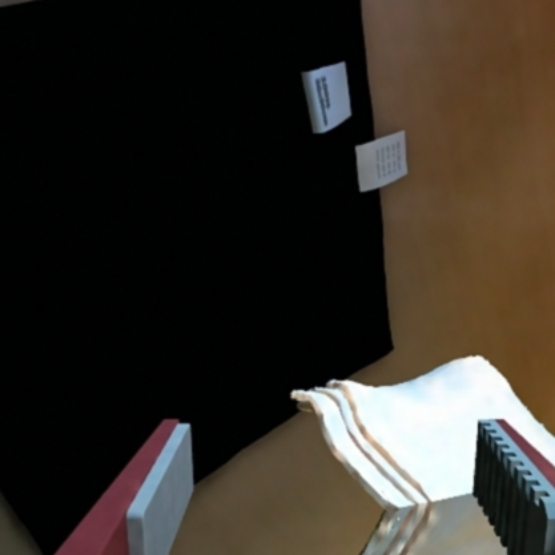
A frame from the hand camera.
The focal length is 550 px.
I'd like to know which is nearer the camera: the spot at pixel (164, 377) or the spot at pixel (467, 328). the spot at pixel (164, 377)
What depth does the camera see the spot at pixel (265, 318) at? 40.2cm
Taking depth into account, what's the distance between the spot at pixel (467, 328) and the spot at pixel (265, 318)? 28.5cm
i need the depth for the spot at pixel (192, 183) 33.5cm
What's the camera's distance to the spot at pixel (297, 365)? 43.7cm
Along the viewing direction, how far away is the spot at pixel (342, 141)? 39.9cm
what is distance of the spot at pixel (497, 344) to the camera 63.9cm
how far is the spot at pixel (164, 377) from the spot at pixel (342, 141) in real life 20.5cm
